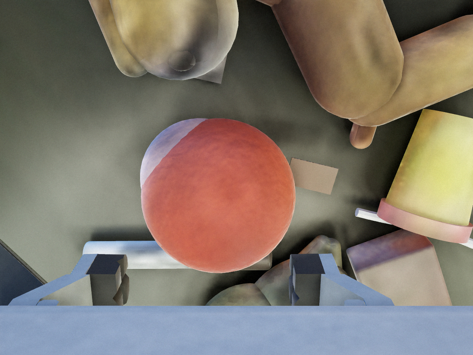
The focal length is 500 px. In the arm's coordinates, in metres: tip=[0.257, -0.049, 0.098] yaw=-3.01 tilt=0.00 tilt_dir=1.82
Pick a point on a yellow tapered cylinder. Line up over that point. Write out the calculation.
Yellow tapered cylinder: pixel (440, 190)
Where the gripper would land: (212, 235)
Error right in the image ≈ 0.107 m
Error up in the image ≈ 0.007 m
Image right, in the arm's axes = (cos(yaw), sin(yaw)) = (cos(-3.01), sin(-3.01)) = (-0.991, -0.131)
Image up, in the arm's axes = (-sin(yaw), cos(yaw)) = (0.131, -0.991)
Move = error right × image right + error up × image up = 0.107 × (-0.991, -0.131) + 0.007 × (0.131, -0.991) = (-0.105, -0.021) m
Goal = tip + move = (0.257, -0.049) + (-0.105, -0.021) = (0.152, -0.070) m
Distance to move = √((-0.105)² + (-0.021)²) = 0.107 m
Lined up before the move (within 0.02 m)? 0.107 ≥ 0.02, so no
